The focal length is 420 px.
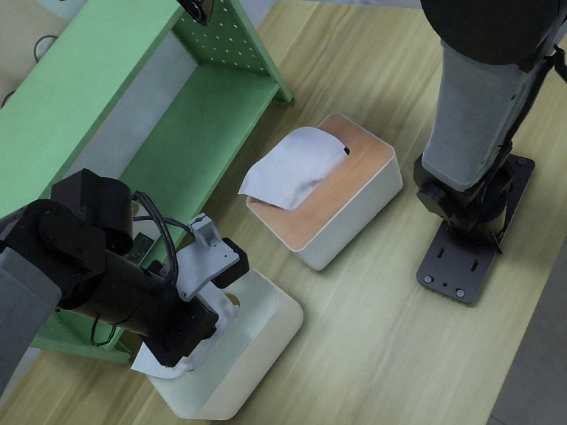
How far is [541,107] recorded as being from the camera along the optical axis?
1.839 ft

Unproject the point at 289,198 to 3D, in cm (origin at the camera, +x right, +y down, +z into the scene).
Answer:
(0.8, -1.9, 54.5)

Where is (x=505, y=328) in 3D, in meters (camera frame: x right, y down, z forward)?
(0.247, 0.129, 0.467)

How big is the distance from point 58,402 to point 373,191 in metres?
0.58

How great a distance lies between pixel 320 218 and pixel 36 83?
413 millimetres

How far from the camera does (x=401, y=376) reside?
19.18 inches

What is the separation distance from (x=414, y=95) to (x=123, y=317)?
520mm

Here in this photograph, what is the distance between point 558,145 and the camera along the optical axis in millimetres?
530

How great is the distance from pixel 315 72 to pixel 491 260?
0.44m

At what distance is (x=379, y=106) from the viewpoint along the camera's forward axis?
2.180 feet

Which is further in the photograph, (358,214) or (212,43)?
(212,43)

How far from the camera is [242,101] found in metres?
0.69

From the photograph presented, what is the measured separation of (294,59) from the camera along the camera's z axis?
788 mm

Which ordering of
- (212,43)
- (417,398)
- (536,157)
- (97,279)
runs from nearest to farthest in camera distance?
(97,279), (417,398), (536,157), (212,43)

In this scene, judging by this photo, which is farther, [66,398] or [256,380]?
[66,398]

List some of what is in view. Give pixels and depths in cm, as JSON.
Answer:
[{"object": "orange wooden lid", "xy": [359, 170], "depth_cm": 52.7}, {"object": "tissue box", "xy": [255, 361], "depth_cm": 51.0}, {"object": "box lid", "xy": [249, 319], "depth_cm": 49.4}, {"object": "white tissue", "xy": [305, 165], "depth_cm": 55.0}]

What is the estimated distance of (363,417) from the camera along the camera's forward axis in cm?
48.4

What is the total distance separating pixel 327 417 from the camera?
499 millimetres
